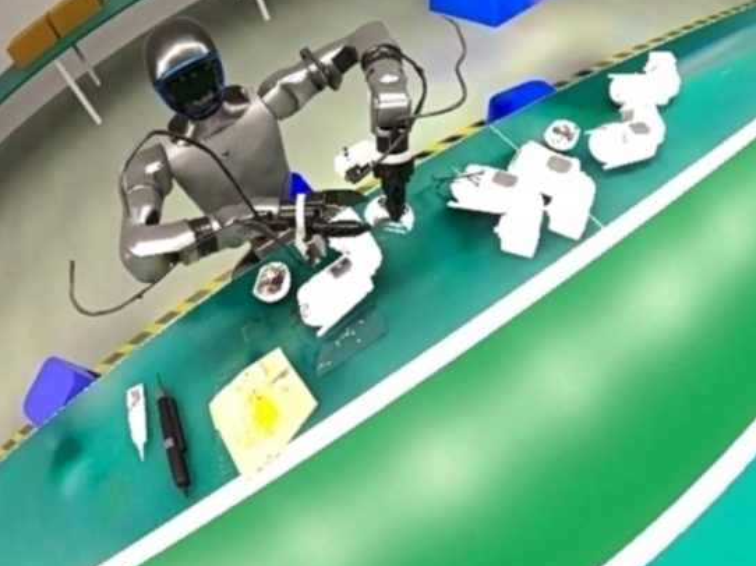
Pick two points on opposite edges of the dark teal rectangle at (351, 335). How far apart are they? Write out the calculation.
Physical span ≈ 13.7 cm
Edges: (316, 358), (382, 316)
Apparent span = sqrt((382 - 316)^2 + (358 - 316)^2) = 78 px
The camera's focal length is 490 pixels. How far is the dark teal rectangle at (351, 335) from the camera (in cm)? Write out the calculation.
Distance from the camera = focal length * physical span / apparent span = 490 * 13.7 / 78 = 86.1 cm
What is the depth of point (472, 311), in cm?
83.2
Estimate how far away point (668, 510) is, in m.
0.609
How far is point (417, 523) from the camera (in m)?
0.664
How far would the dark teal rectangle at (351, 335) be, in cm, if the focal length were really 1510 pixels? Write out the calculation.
Distance from the camera = focal length * physical span / apparent span = 1510 * 13.7 / 78 = 265.2 cm
